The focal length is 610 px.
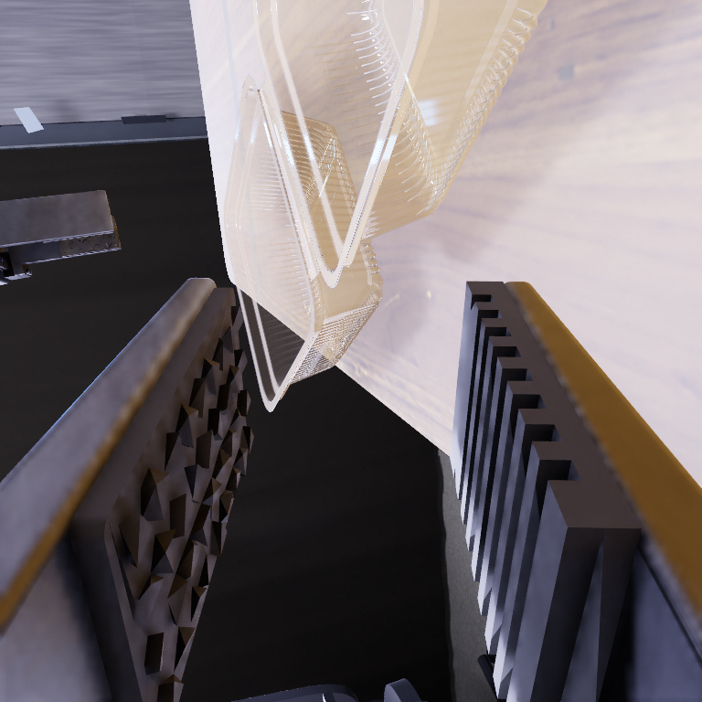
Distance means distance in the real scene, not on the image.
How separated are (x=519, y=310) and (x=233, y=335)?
30mm

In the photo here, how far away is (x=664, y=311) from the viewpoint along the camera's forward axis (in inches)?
5.13

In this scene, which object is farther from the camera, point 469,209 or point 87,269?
point 87,269

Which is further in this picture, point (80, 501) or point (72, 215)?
point (72, 215)

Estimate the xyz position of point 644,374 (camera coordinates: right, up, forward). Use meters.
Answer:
(0.067, -0.005, 0.138)

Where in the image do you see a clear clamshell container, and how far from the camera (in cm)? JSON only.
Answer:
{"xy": [343, 161], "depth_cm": 22.5}

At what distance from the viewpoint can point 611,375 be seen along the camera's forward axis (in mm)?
149

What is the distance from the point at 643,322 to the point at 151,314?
1.902 meters

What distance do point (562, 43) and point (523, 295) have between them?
111 mm

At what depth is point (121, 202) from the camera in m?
1.814

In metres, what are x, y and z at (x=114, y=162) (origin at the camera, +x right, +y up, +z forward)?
(-0.696, 0.556, 1.796)

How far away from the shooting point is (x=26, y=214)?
1.106 feet

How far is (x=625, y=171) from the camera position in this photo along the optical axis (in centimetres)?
13.4

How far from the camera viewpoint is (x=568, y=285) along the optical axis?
0.158 m

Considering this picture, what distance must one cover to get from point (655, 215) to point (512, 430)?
10.2cm

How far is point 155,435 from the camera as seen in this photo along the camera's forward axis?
0.141 ft

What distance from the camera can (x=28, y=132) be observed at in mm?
1667
